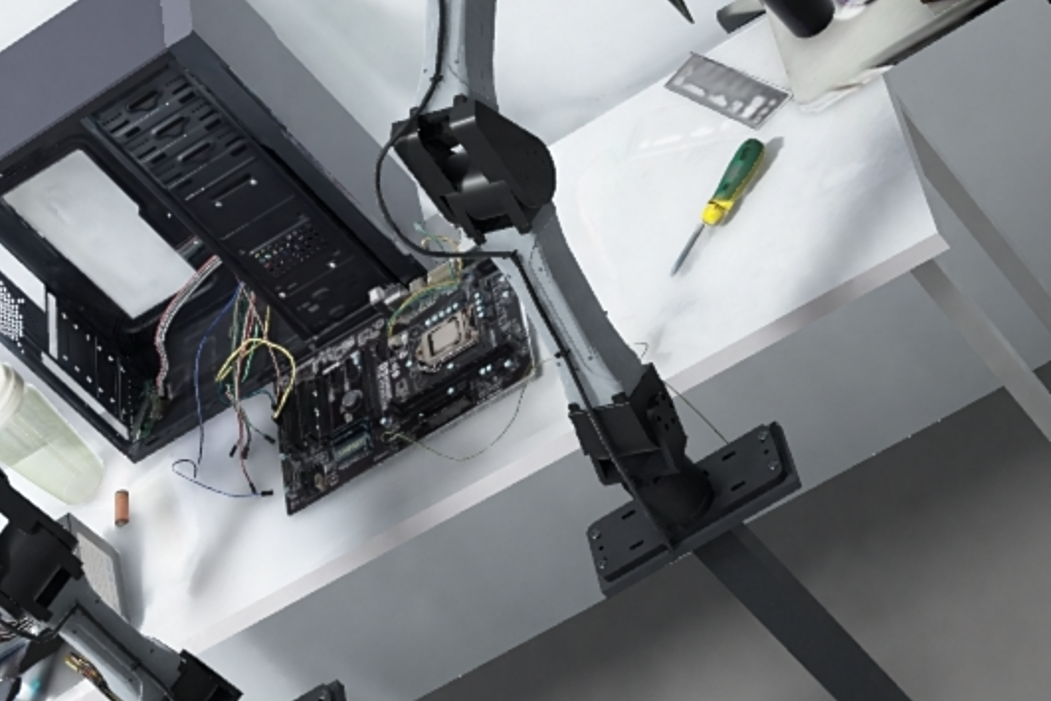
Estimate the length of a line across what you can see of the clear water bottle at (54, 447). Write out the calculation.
Physical size ≈ 7.4 cm
Opposite edges: (27, 479), (71, 427)
Size in the image = sqrt((71 - 27)^2 + (479 - 427)^2) = 68 px
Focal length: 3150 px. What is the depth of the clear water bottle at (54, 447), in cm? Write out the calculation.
Distance = focal length * physical size / size in the image = 3150 * 7.4 / 68 = 342.8 cm
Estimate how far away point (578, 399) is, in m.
2.816
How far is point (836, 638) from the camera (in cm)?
300.2
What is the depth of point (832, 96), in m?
3.113
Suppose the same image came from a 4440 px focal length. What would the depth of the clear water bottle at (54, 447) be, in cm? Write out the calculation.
Distance = focal length * physical size / size in the image = 4440 * 7.4 / 68 = 483.2 cm
